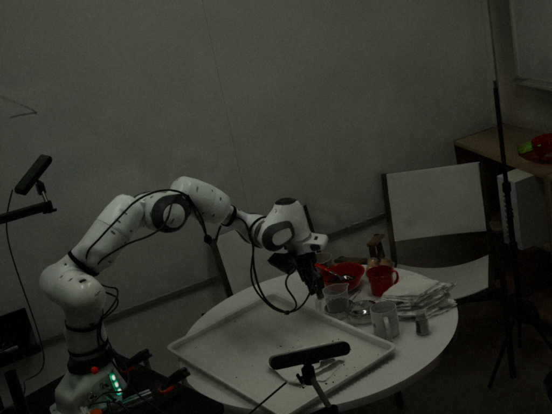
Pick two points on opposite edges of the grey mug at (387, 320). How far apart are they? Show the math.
Physical span: about 8.1 cm
Edge pixels: (372, 323), (398, 319)
Apparent span = sqrt((398 - 372)^2 + (323 - 319)^2) = 26 px
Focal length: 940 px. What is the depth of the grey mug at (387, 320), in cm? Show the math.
Depth = focal length * physical span / apparent span = 940 * 8.1 / 26 = 292.8 cm
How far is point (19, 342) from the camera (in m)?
3.647
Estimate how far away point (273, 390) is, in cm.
272.5
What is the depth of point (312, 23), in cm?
383.9
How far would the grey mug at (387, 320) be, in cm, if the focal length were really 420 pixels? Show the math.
Depth = focal length * physical span / apparent span = 420 * 8.1 / 26 = 130.8 cm
